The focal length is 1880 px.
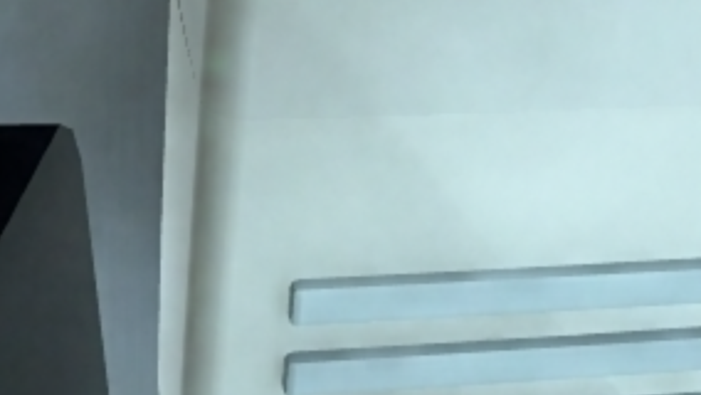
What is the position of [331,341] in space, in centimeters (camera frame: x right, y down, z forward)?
(-0.1, 0.9, 12.1)

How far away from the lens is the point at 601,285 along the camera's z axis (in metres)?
0.12

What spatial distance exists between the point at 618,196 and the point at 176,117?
2.9 centimetres

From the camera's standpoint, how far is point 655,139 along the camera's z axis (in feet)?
0.38

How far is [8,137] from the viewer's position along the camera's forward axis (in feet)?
0.27

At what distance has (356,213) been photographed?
0.376 ft

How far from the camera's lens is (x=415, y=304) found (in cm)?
11.9

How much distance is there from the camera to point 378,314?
0.389 ft

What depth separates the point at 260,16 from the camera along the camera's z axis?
10.5 cm

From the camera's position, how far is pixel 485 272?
0.390ft

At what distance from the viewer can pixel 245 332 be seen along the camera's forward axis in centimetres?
11.9

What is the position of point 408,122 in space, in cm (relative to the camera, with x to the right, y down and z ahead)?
(0.3, -0.4, 11.1)

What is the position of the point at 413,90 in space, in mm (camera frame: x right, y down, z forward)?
(4, -6, 110)
